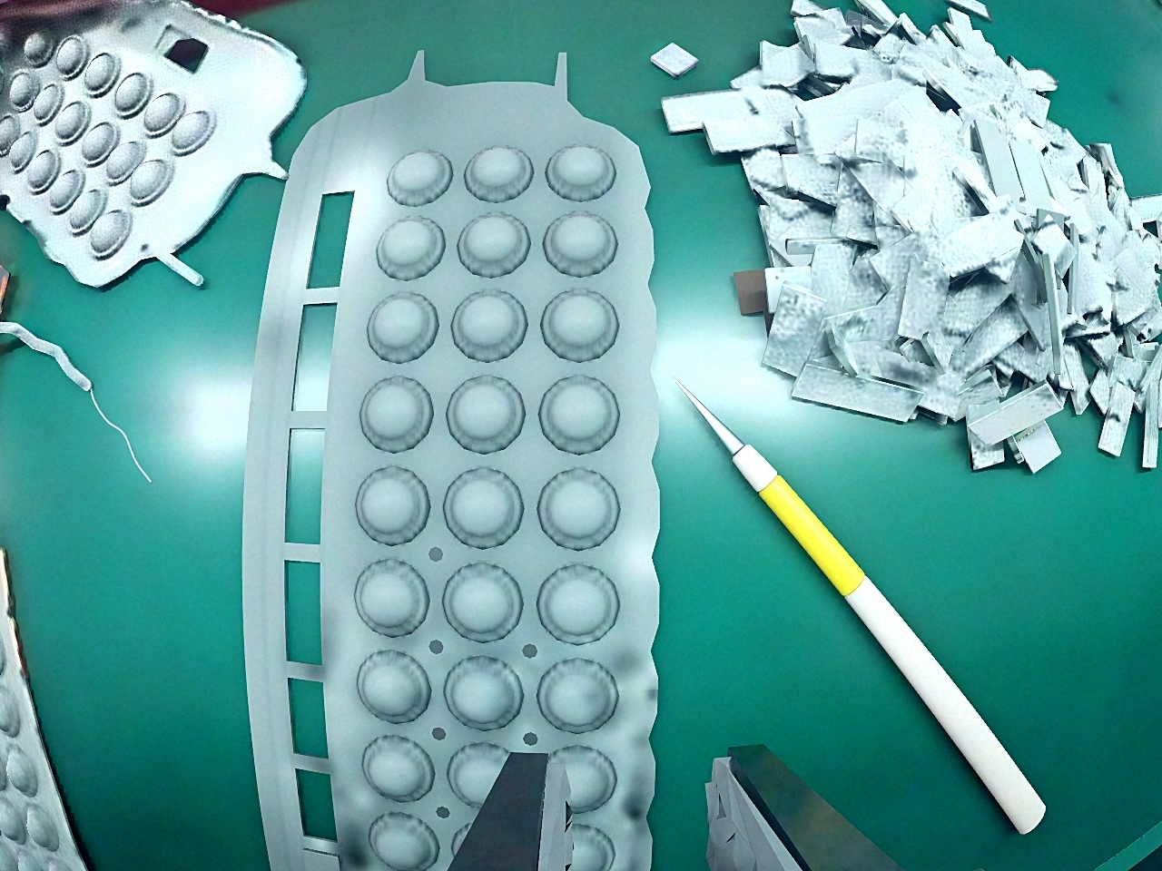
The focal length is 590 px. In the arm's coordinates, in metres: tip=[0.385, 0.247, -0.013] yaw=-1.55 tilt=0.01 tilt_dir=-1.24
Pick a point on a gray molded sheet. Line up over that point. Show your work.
Gray molded sheet: at (452, 569)
Where the gripper would land: (606, 665)
Error right in the image: about -0.038 m
Error up in the image: about 0.023 m
Image right, in the arm's axes = (cos(yaw), sin(yaw)) = (cos(-1.55), sin(-1.55)) = (0.021, -1.000)
Image up, in the arm's axes = (-sin(yaw), cos(yaw)) = (1.000, 0.021)
Move = error right * image right + error up * image up = -0.038 * (0.021, -1.000) + 0.023 * (1.000, 0.021) = (0.022, 0.038) m
Target = tip + move = (0.385, 0.247) + (0.022, 0.038) = (0.407, 0.285) m
Length of the move = sqrt(0.022^2 + 0.038^2) = 0.044 m
Lined up to begin with (within 0.02 m)? 0.044 >= 0.02, so no
